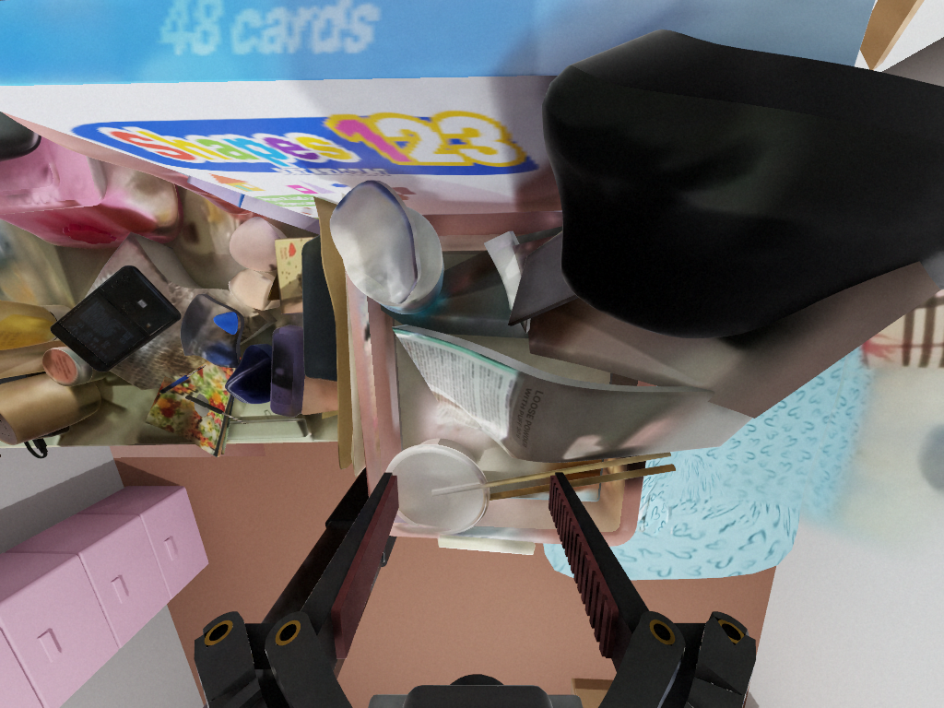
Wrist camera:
Q1. how far is pixel 374,408 away from the gripper tips
A1. 89 mm

Q2. Relative to my fingertips, how far to the side is the translucent tub near 456,509?
A2. 13 mm left

Q3. Along the direction of approach, how far does the translucent tub near 456,509 lie ahead of the tips?
A3. 36 mm

Q4. Should the hand be moved left or right to match up with the bubble wrap sheet near 147,369?
A4. left

Q5. how far do I still have to push forward to be even with pixel 112,203
A5. 136 mm

Q6. Left or right of the gripper: pixel 112,203?
A6. left

